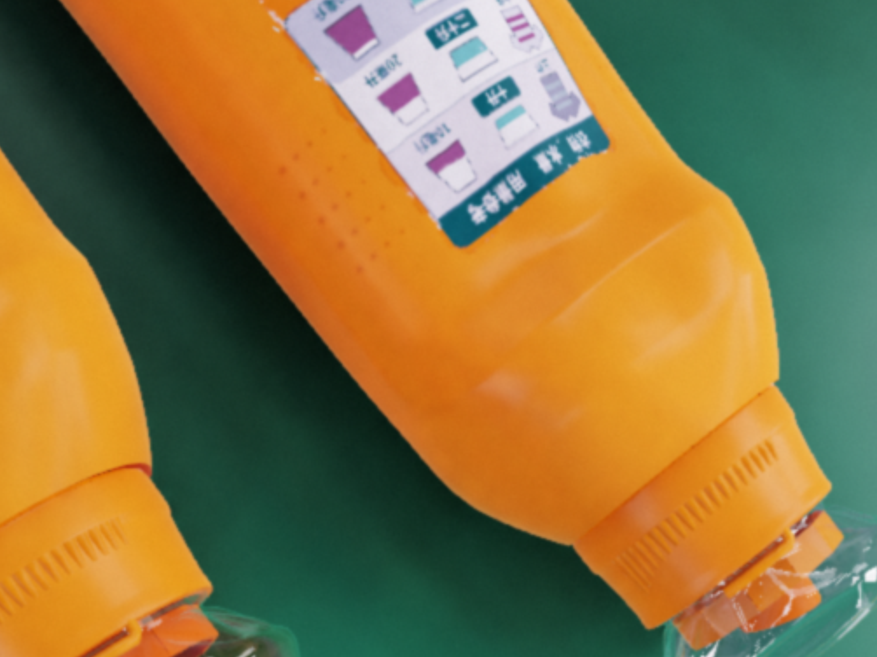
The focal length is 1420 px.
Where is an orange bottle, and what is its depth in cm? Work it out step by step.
Position in the image: (654, 360)
Endpoints: (312, 327), (621, 80)
Apparent span = √((621 - 312)² + (327 - 80)²) = 396 px
Physical span ≈ 8.2 cm
Depth = focal length × physical span / apparent span = 1420 × 8.2 / 396 = 29.4 cm
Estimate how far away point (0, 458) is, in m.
0.24
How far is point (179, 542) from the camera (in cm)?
26.4
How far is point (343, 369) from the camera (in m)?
0.32
